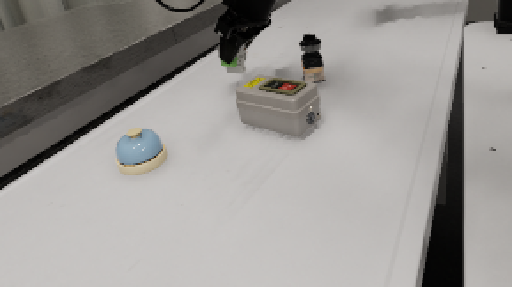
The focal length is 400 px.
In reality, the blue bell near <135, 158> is 0.056 m wide.
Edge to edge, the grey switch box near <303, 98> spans 0.066 m.
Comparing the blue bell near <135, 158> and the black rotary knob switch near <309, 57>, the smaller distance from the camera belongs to the blue bell.
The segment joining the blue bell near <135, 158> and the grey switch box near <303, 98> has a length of 0.205 m.
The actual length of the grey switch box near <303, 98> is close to 0.106 m.
